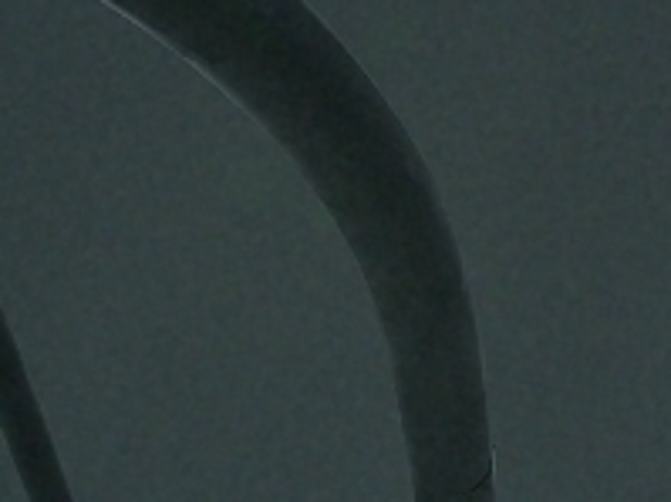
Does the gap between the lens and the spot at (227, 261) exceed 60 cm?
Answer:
yes
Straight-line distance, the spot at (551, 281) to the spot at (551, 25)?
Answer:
around 6.5 cm
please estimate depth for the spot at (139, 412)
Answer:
around 96.4 cm
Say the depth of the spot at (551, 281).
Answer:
around 98.3 cm
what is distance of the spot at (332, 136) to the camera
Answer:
around 31.3 cm
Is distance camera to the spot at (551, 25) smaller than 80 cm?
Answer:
no
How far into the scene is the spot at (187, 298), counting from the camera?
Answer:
around 97.2 cm
